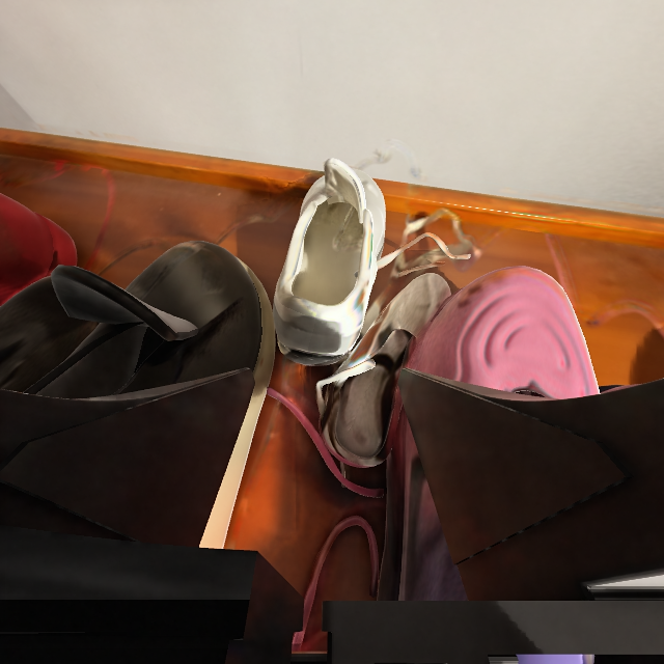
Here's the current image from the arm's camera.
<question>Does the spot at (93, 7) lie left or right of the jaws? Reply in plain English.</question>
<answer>Left, that's it.</answer>
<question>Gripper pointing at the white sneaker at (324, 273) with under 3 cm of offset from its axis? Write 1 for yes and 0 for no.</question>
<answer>1</answer>
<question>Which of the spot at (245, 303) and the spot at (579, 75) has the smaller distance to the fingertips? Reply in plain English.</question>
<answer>Closest is the spot at (245, 303).</answer>
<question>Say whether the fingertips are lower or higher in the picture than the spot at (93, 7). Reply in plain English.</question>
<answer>The fingertips are lower in the picture.</answer>
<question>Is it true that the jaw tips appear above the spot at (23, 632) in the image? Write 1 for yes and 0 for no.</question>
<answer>1.</answer>
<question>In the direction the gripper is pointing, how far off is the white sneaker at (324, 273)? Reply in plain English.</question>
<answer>Roughly 13.1 cm.</answer>
